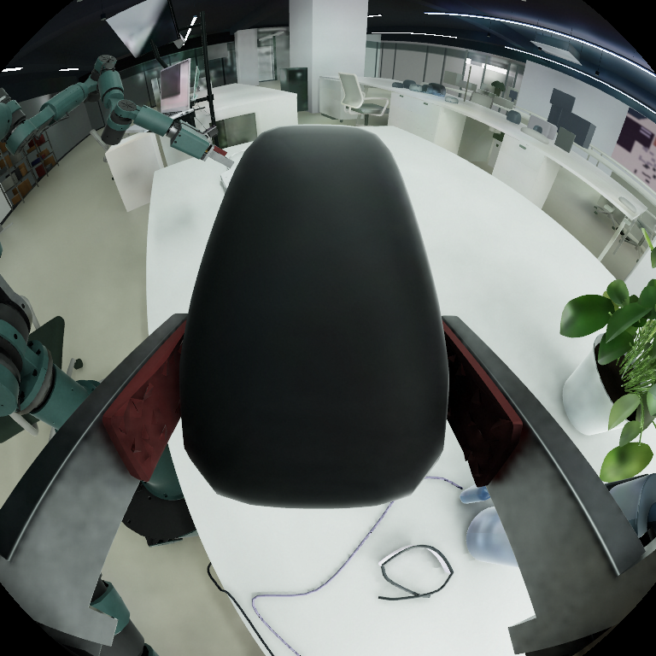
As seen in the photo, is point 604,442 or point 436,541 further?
point 604,442

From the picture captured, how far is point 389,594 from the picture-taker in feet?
0.718

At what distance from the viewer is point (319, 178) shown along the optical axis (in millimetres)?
62

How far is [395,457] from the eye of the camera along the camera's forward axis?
43 millimetres

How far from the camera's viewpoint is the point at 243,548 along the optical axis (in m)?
0.250

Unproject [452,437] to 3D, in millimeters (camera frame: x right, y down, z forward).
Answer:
(164, 145, 335)

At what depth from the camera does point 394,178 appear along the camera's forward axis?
2.70 inches

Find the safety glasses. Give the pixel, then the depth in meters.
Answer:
(446, 565), 0.223 meters

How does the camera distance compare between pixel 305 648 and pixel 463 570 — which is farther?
pixel 463 570

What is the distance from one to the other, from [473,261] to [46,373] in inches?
31.80

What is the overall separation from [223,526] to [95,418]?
332mm

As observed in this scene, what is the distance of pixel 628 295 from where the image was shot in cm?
21.4

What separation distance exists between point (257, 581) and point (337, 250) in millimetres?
358

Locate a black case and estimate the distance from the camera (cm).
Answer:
[343,339], 4.5 cm

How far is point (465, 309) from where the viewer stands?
0.466m

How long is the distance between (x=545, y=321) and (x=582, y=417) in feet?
0.721

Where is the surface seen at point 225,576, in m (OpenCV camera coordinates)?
(-0.118, 0.287, 0.226)

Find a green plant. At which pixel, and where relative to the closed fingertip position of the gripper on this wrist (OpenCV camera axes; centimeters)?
(606, 371), offset (41.2, 5.9, 20.2)

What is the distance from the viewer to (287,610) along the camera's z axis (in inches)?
8.12

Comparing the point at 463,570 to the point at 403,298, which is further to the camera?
the point at 463,570
